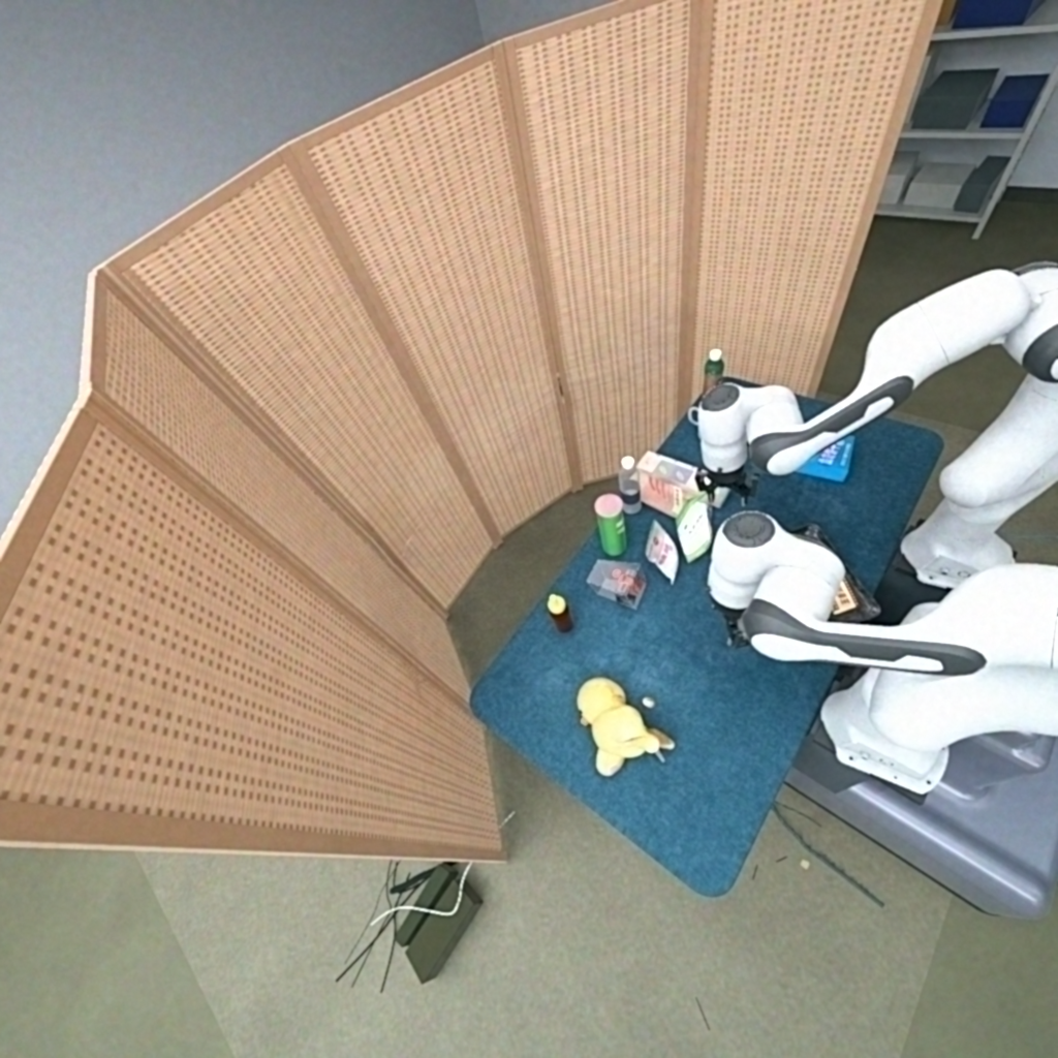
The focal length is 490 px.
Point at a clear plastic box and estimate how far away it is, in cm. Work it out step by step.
Position in the image: (621, 578)
Edges: (593, 569), (643, 589)
Span in the image = sqrt((643 - 593)^2 + (589 - 569)^2) = 54 px
Physical span: about 15.0 cm
Depth = focal length * physical span / span in the image = 490 * 15.0 / 54 = 136.1 cm
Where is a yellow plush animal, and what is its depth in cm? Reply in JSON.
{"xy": [608, 715], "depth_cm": 109.2}
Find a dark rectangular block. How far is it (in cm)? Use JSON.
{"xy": [435, 955], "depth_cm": 151.3}
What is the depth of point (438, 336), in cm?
158.7
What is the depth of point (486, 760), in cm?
183.7
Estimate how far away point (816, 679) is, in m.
1.130
